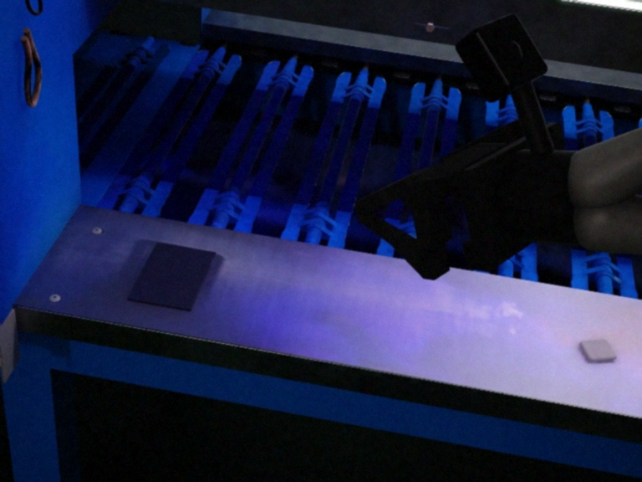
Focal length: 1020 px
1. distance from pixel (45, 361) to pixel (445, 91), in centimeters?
The distance is about 94 centimetres.
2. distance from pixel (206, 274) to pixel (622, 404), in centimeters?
The distance is about 55 centimetres.
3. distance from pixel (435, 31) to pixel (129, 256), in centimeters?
The distance is about 50 centimetres.
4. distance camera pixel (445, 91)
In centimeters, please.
I'd estimate 199 centimetres.
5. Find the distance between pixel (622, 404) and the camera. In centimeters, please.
Close to 122 centimetres.
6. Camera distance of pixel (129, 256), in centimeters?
Roughly 137 centimetres.
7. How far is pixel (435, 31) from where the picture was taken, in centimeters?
Roughly 128 centimetres.
